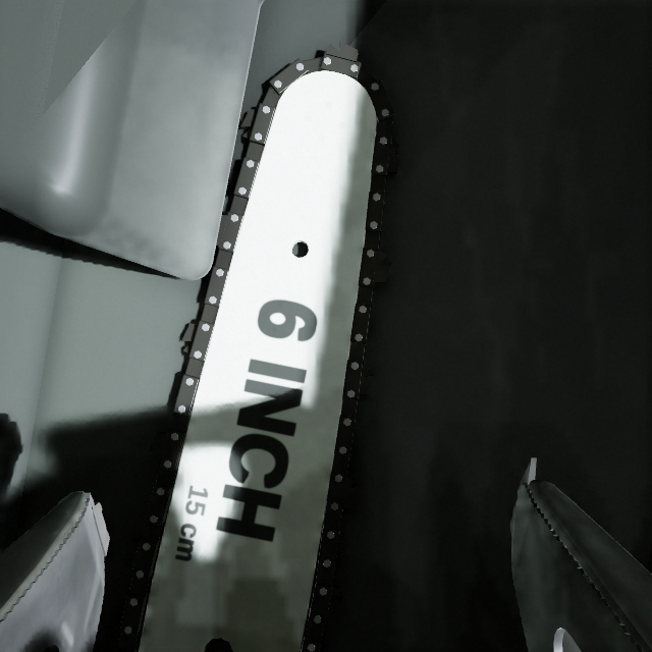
Depth reading at the saw chain at 165,458? Use centimeters. -> 14.2 cm
Say whether the chainsaw guide bar at 265,375 is located less than 20 cm from the camera that shot this. Answer yes or no. -> yes
Distance of point 549,340 from the lens? Use centimeters. -> 14.4 cm
As seen in the photo, which lies farther from the camera: point 140,130 or point 455,429? -> point 455,429
what depth is point 531,378 at
Use centimeters. -> 14.4 cm
